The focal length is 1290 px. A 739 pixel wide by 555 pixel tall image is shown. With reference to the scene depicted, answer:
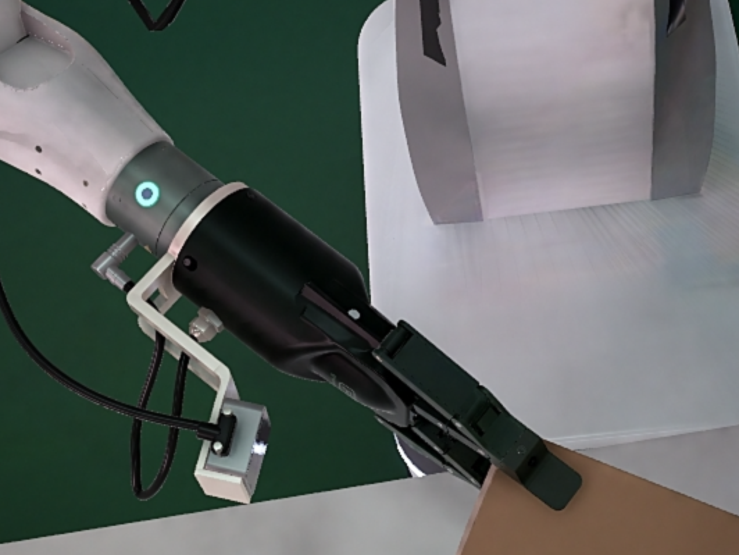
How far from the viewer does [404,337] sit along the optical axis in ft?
2.109

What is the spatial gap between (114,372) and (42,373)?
10.1cm

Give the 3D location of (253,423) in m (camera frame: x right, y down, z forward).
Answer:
(-0.060, 0.075, 0.663)

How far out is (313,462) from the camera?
1613mm

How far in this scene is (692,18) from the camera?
3.781 feet

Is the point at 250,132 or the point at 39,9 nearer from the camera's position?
the point at 250,132

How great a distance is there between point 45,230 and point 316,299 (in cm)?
125.3

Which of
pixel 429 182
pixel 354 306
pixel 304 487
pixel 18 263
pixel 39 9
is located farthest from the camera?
pixel 39 9

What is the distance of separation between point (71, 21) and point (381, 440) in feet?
2.853

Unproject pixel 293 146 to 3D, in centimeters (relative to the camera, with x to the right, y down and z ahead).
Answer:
(-10.8, -18.7, 184.1)

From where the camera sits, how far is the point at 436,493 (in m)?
0.849

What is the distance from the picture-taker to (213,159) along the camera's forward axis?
185.3 centimetres

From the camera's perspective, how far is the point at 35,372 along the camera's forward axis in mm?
1738

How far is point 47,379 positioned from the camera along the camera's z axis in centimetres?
173.0

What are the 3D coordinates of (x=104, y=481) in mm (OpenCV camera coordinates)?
(-337, 260, 1647)

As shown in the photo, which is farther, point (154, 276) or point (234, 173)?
point (234, 173)

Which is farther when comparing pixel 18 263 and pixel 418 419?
pixel 18 263

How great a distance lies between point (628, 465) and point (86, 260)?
1.133 m

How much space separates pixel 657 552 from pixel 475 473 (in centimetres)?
11.2

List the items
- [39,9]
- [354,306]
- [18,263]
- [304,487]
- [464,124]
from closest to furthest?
[354,306], [464,124], [304,487], [18,263], [39,9]

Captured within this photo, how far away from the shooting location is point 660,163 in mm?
1289

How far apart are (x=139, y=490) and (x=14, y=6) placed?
0.947ft

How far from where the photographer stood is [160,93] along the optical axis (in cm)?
192.4
